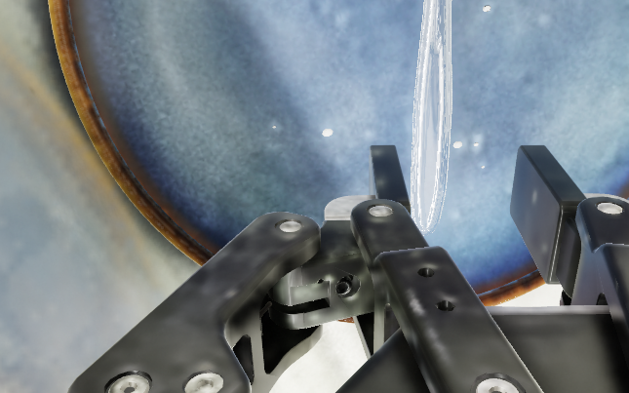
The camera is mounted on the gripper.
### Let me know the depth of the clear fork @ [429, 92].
8.1 in.

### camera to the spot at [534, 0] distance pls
8.1 in.

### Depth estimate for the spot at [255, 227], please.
4.7 in.

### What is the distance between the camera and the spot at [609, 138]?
8.6 in.

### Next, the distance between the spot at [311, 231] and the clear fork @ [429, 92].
4.1 in.

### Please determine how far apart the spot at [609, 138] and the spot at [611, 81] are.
0.8 in.

